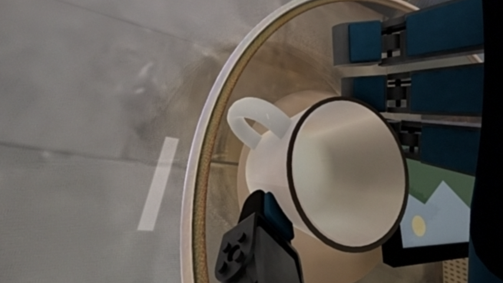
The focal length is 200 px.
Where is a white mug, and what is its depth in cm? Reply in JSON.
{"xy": [329, 180], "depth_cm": 18.0}
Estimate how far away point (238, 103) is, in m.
0.118
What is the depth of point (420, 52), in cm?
11.0
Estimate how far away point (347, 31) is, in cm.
12.1
